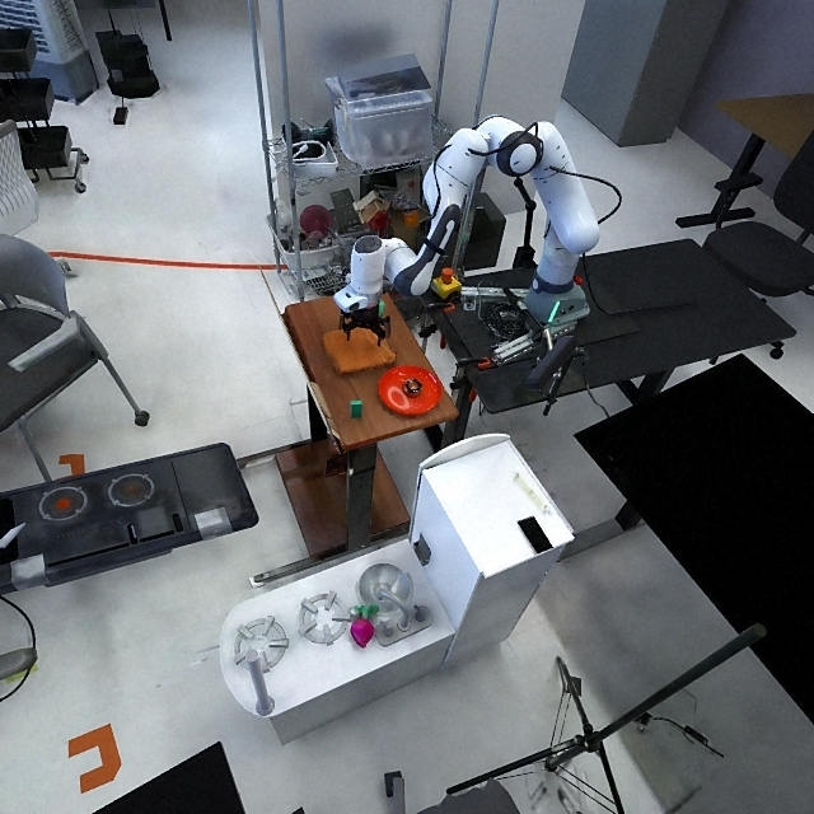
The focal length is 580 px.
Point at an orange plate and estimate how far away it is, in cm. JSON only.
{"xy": [434, 388], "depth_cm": 171.5}
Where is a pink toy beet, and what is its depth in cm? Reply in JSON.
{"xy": [361, 636], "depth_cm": 149.4}
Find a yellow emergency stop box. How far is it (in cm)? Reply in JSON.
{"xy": [443, 285], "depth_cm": 195.9}
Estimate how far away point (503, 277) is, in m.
2.11
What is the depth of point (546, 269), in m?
1.76
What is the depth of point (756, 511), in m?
1.56
